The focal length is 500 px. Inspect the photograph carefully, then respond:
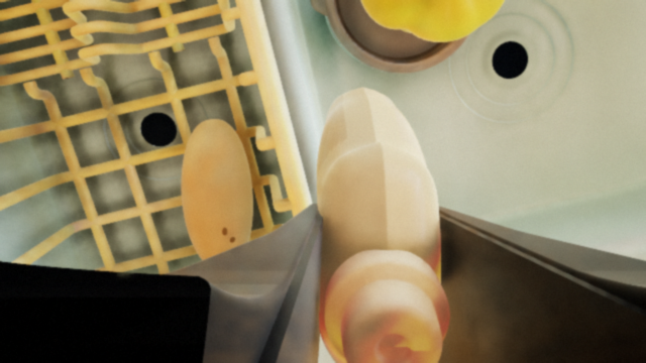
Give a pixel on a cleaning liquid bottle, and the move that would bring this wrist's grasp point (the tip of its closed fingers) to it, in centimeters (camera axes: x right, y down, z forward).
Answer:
(375, 317), offset (-0.2, 1.0, -4.3)

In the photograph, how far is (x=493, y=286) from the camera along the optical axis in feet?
0.21

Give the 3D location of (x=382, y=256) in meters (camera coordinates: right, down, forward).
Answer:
(0.009, 0.011, 0.076)

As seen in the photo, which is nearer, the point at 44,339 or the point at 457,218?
the point at 44,339

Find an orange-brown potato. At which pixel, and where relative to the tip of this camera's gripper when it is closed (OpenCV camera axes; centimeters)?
[204,196], offset (-5.9, -0.2, 9.5)

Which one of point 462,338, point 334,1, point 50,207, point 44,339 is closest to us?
point 44,339

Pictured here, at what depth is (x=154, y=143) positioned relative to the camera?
0.26 metres

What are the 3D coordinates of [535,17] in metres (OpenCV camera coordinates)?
(0.103, -0.079, 0.240)

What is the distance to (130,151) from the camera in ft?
0.78

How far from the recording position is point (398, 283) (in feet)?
0.24

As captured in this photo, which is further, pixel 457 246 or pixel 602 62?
pixel 602 62

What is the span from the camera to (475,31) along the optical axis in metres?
0.24

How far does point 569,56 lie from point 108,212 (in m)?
0.24

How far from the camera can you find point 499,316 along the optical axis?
63 millimetres

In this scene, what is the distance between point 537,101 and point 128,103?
197 mm

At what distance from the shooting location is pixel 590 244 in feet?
0.69

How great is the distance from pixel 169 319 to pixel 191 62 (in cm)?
20.2

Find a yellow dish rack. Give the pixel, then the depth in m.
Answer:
(263, 48), 0.171 m

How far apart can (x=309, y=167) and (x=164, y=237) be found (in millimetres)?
100

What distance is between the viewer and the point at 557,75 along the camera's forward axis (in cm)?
24.7
